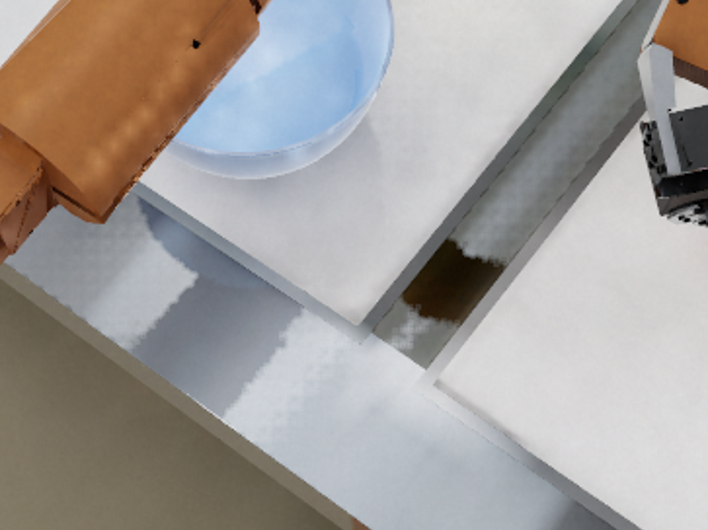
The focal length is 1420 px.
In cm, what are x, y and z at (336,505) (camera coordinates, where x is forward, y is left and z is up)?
(69.1, 0.9, -11.8)

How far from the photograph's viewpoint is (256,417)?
0.707m

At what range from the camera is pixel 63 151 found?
0.543 meters

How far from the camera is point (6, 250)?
1.904ft

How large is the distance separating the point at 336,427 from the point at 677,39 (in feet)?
0.846

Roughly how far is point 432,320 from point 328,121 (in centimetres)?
12.1

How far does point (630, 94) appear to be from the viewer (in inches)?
31.10

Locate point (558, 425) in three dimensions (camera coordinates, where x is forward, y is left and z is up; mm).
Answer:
(708, -101, -80)

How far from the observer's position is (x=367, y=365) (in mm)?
720

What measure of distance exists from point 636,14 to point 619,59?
1.27 inches

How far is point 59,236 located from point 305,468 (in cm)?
18.3

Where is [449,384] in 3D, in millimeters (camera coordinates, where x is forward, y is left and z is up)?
(716, -48, -60)

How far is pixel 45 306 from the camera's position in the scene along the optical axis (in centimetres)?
76.1

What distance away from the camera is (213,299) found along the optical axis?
73.4 centimetres

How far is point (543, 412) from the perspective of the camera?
0.710 meters

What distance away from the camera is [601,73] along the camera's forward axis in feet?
2.610
